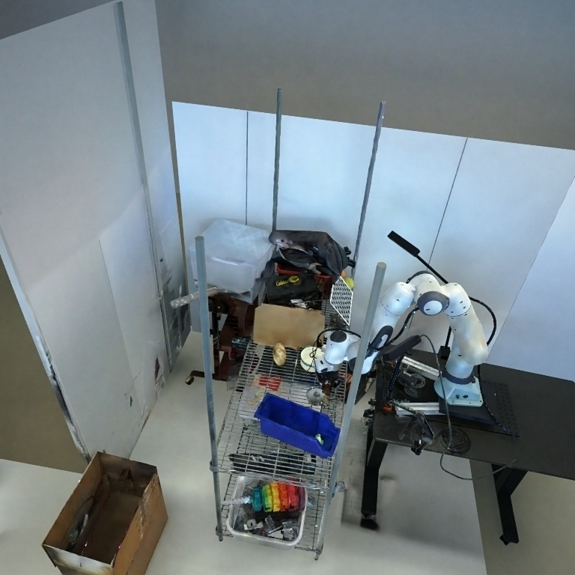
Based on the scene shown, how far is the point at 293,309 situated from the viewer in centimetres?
247.6

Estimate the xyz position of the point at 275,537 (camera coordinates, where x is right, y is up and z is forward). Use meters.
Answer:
(-0.054, -1.155, 2.210)

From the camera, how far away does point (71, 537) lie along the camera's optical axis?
2134 mm

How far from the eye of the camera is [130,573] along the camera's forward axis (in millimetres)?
2116

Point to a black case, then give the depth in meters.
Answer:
[275,287], 2.504 meters

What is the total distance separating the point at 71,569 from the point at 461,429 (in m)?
1.788

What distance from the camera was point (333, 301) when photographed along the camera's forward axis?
8.623 feet

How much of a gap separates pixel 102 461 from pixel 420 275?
1713mm

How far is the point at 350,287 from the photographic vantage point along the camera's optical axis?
2893 millimetres

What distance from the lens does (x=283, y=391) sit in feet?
9.308

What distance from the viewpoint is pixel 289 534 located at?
7.310 feet

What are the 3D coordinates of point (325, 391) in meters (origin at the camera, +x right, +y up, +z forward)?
(0.174, -0.481, 2.200)

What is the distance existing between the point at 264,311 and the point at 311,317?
0.247 meters

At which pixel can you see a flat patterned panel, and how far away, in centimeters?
[338,292], 272.3 centimeters

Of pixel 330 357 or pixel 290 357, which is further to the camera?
pixel 290 357

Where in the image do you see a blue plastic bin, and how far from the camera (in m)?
[305, 428], 2.140 m

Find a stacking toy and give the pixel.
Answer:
(270, 495)

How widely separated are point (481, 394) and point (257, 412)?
1009 millimetres

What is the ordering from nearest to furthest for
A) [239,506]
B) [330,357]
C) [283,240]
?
[330,357] → [239,506] → [283,240]

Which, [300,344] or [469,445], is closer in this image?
[469,445]

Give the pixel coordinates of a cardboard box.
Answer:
[117,525]

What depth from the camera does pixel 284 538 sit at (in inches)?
90.07
